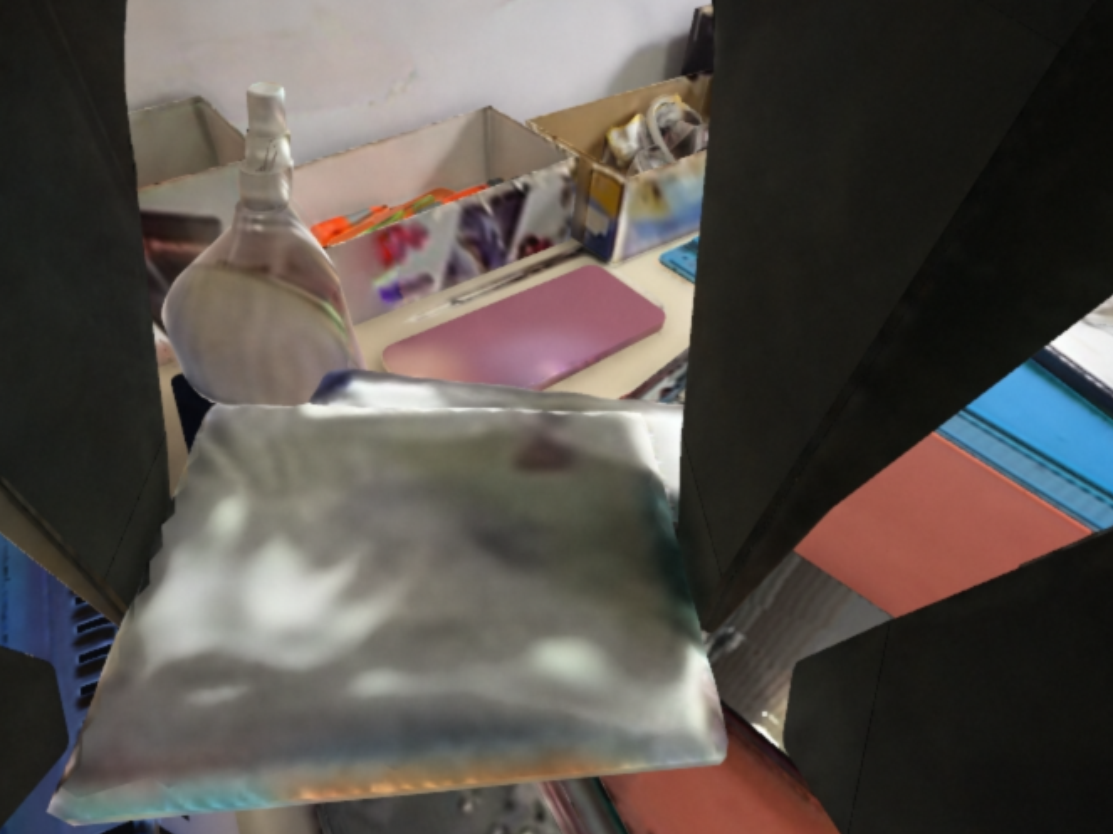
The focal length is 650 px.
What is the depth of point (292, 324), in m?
0.256
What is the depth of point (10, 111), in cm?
6.6
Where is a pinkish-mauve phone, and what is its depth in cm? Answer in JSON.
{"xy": [585, 333], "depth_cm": 36.4}
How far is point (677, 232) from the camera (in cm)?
43.8
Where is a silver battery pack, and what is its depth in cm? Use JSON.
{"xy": [477, 514], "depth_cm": 9.4}
